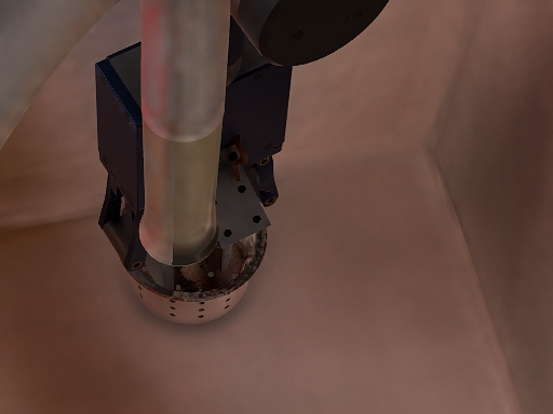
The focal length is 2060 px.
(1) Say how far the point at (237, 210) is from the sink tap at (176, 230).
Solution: approximately 0.456 metres
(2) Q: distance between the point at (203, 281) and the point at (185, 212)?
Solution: approximately 0.591 metres
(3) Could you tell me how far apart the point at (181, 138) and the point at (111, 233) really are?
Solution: approximately 0.551 metres
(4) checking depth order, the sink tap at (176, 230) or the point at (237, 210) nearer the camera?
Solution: the sink tap at (176, 230)
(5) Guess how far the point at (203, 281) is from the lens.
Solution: approximately 1.107 metres
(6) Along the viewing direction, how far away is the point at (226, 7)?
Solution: approximately 0.450 metres
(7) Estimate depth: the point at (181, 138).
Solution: approximately 0.486 metres
